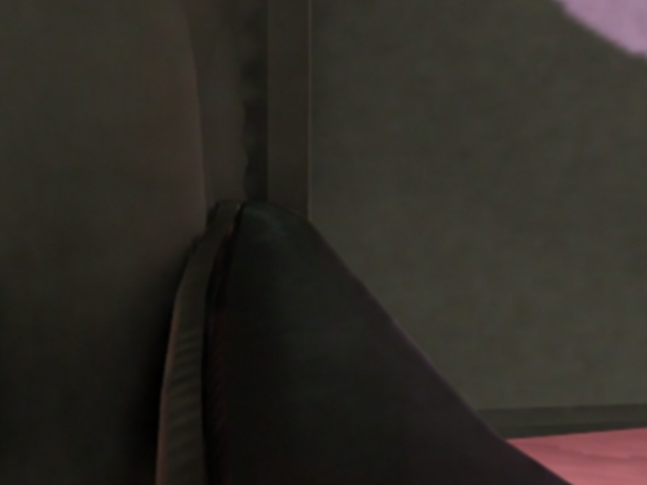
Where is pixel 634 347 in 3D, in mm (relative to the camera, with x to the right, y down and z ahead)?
(31, 11, 153)

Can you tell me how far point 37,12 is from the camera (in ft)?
0.225

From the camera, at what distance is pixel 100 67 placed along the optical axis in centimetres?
6.7

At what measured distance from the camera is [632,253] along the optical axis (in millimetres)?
152

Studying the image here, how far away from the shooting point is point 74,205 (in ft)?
0.208

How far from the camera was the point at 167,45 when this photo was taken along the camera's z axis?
70mm

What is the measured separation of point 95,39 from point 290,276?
1.5cm

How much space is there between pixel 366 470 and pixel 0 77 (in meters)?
0.033

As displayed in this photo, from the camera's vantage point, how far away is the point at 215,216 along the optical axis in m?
0.072

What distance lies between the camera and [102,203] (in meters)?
0.064

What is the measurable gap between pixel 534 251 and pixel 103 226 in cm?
9.3

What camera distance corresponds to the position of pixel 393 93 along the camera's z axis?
0.150 metres

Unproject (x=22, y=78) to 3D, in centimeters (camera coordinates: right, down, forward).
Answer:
(-1.3, -0.7, 6.6)

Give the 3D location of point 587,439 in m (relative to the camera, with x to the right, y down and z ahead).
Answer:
(0.030, 0.022, 0.171)

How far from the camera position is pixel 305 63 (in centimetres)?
7.8
